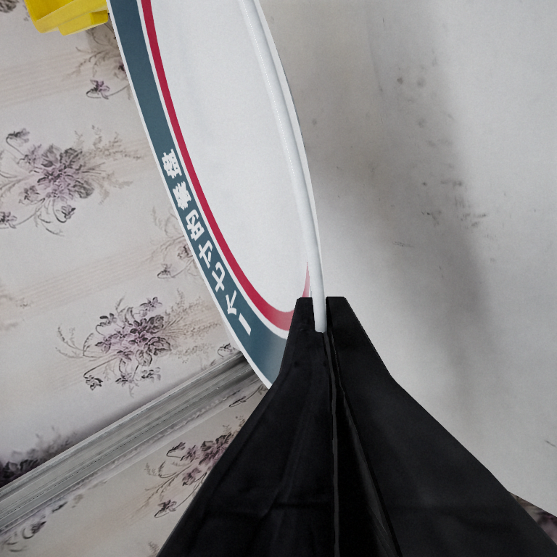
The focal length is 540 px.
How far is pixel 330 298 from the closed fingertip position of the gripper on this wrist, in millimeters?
9

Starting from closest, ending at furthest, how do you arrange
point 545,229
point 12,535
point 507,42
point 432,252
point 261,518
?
point 261,518 < point 507,42 < point 545,229 < point 432,252 < point 12,535

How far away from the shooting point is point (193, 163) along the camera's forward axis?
236mm

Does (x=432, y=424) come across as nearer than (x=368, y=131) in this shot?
Yes

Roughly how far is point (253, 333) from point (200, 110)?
8.8 cm

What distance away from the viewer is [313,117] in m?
0.385

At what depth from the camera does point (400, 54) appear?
0.298m

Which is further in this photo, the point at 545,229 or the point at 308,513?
the point at 545,229

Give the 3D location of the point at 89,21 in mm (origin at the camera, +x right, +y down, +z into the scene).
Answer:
(-138, -187, 390)

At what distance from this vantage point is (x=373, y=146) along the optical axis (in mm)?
347

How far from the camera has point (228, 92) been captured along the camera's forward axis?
0.161 meters

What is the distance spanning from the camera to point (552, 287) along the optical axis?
282 millimetres

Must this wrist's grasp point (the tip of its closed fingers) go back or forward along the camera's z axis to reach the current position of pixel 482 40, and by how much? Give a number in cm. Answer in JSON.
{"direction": "forward", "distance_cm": 12.4}

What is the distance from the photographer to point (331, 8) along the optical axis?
0.327 metres

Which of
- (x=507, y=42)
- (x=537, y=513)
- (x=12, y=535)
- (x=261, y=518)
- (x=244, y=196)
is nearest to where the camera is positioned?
(x=261, y=518)

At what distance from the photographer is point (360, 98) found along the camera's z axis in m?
0.339

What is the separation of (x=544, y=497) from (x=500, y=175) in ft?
0.724

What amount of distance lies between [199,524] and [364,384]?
3.9cm

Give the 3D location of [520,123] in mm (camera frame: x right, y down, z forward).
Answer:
(117, -75, 258)

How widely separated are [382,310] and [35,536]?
1.485 feet

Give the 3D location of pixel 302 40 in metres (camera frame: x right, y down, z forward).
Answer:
(0.016, -0.160, 0.361)

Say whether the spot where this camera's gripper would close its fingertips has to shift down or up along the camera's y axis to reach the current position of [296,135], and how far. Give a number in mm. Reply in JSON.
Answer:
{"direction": "up", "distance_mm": 35}

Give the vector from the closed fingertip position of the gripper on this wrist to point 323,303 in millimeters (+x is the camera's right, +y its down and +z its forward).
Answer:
(-1, -5, -25)

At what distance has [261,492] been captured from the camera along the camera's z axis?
0.071 metres

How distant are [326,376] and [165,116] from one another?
0.176m

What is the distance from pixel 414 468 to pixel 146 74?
0.679 ft

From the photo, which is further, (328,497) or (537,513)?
(537,513)
